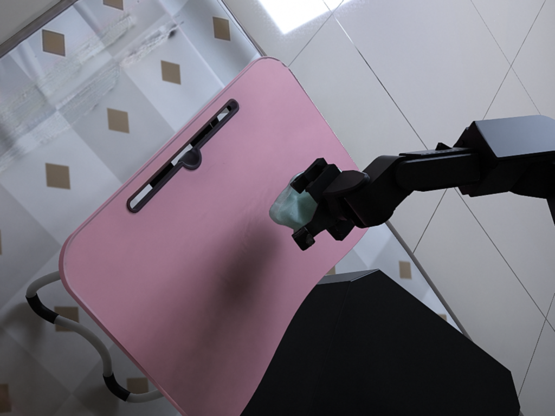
> I need the depth offset of the spot at <131, 56> relative to the spot at <482, 161>, please. Reply in plain English.
It's 33.0 centimetres farther away.
> I need the depth offset of the spot at <323, 257> relative to the spot at <526, 170>, please. Reply in plain English.
It's 17.2 centimetres farther away.
> How much is the distance from the spot at <323, 257> to the spot at <131, 56>? Reply in plain English.
Approximately 55.8 centimetres.
> At what distance from the camera does the spot at <348, 179> appear? Reply in plain English.
107.4 centimetres, roughly.
> Is the camera more than 50 centimetres away from the spot at <141, 345>?
Yes.
> i need the depth for the spot at <362, 194>
Reply in plain English.
Its depth is about 103.4 centimetres.
> How far apart are the spot at <348, 179> and the spot at <526, 170> in real space, point to point? Reply in plain English.
~29.9 centimetres
> I want to know how far the spot at <362, 194> is from the spot at <482, 161>. Reply in plain English.
20.6 centimetres
